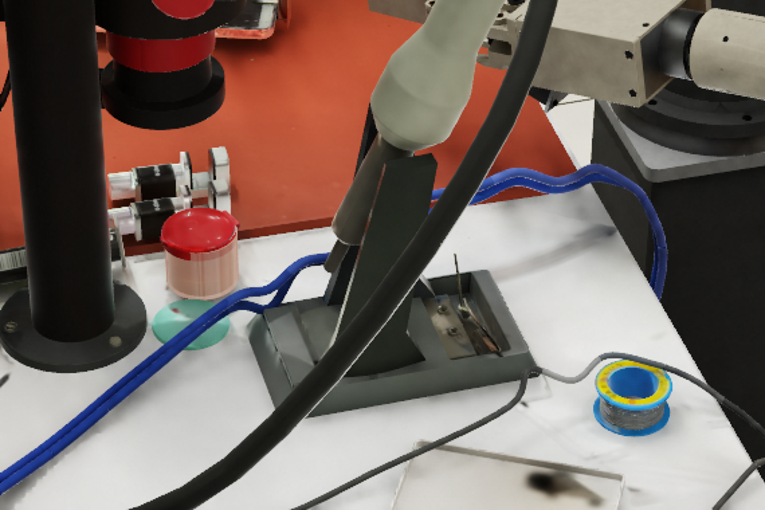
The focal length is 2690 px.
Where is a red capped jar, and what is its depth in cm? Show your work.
Location: (207, 266)
Edge pixels: (166, 280), (238, 261)
Size in pixels = √((238 − 166)² + (280 − 261)²) = 74 px
True size ≈ 4.1 cm
Distance from the camera = focal length × true size ÷ size in pixels = 2690 × 4.1 ÷ 74 = 149.0 cm
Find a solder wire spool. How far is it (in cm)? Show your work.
Location: (636, 380)
Edge pixels: (598, 395), (666, 402)
Size in pixels = √((666 − 598)² + (402 − 395)²) = 68 px
True size ≈ 3.5 cm
Distance from the camera = focal length × true size ÷ size in pixels = 2690 × 3.5 ÷ 68 = 138.5 cm
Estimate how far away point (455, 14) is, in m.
1.300
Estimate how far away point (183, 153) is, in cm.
153.0
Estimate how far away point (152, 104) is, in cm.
139.2
